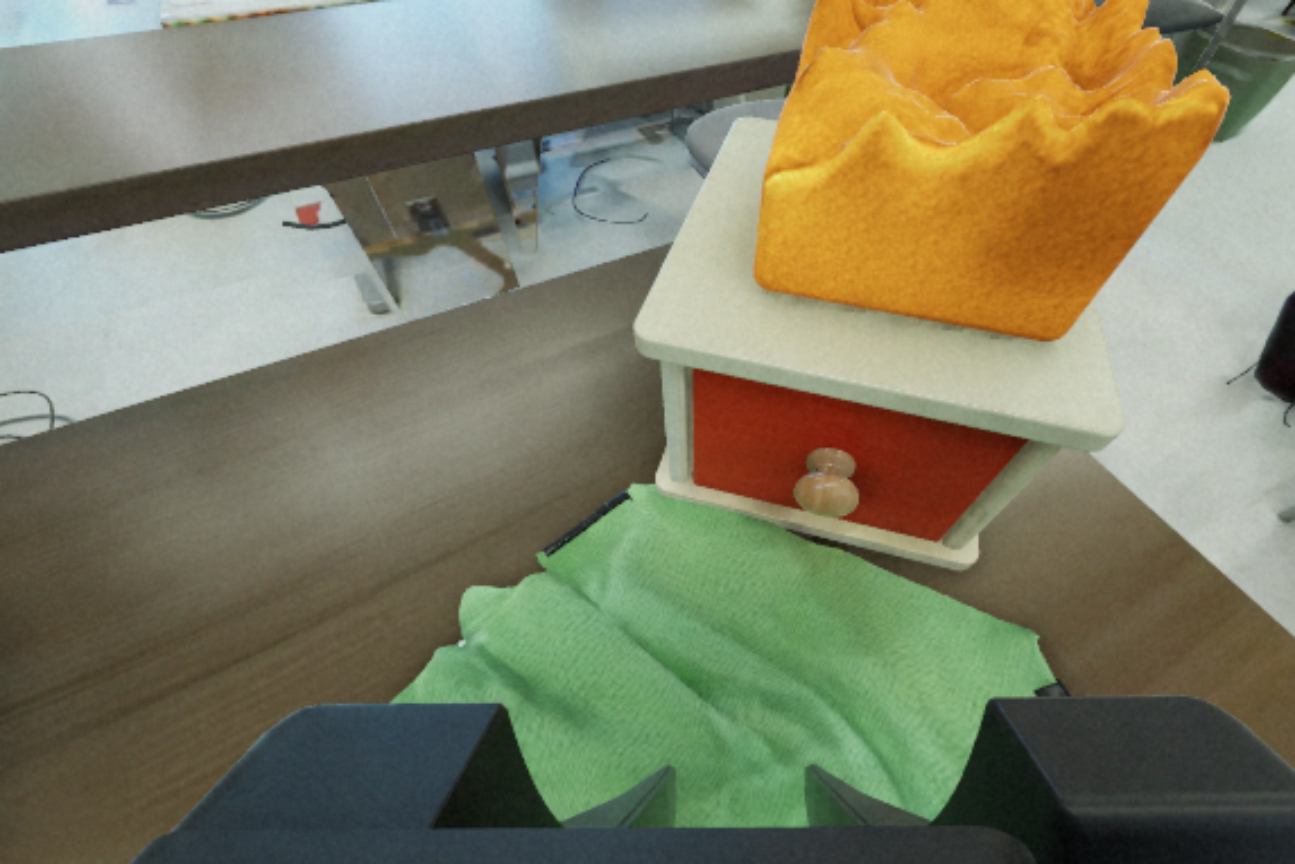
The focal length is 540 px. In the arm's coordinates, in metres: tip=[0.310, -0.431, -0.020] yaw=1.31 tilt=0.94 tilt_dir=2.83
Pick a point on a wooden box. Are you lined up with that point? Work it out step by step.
Wooden box: pixel (907, 430)
Where the gripper would land, going straight down: (728, 790)
Offset right in the picture ≈ 0.058 m
Offset up in the picture ≈ 0.096 m
Picture right, in the arm's axes = (cos(yaw), sin(yaw)) = (cos(1.31), sin(1.31)) = (0.258, 0.966)
Picture up, in the arm's axes = (-sin(yaw), cos(yaw)) = (-0.966, 0.258)
Move = offset right × picture right + offset up × picture up = 0.058 × (0.258, 0.966) + 0.096 × (-0.966, 0.258) = (-0.078, 0.081) m
Goal = tip + move = (0.310, -0.431) + (-0.078, 0.081) = (0.232, -0.350) m
Distance to move = √((-0.078)² + 0.081²) = 0.112 m
Lined up (within 0.02 m)? 0.112 ≥ 0.02, so no
